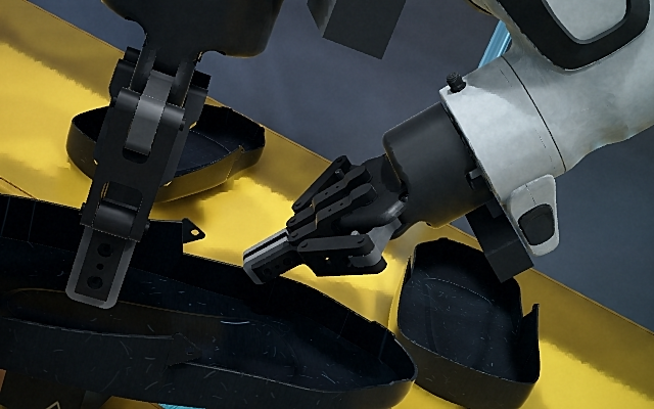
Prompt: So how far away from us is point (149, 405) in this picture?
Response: 140.1cm

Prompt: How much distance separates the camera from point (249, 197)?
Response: 96.0cm

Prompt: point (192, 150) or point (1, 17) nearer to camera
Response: point (192, 150)

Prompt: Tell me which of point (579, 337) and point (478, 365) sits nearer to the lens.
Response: point (478, 365)

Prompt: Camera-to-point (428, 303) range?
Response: 87.7cm

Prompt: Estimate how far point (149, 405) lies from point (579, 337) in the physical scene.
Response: 76.8cm

